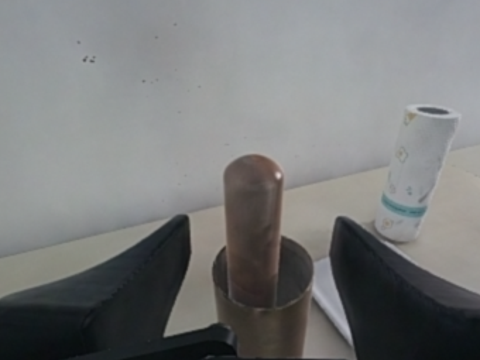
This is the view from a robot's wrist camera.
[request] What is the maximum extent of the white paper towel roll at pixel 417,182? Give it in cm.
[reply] Best guess, 25.0 centimetres.
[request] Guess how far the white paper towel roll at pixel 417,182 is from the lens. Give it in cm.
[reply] Somewhere near 48.8 centimetres.
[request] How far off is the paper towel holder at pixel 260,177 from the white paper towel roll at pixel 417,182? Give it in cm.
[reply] Estimated: 46.1 centimetres.
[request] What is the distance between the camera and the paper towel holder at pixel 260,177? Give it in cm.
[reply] 11.2 centimetres from the camera.
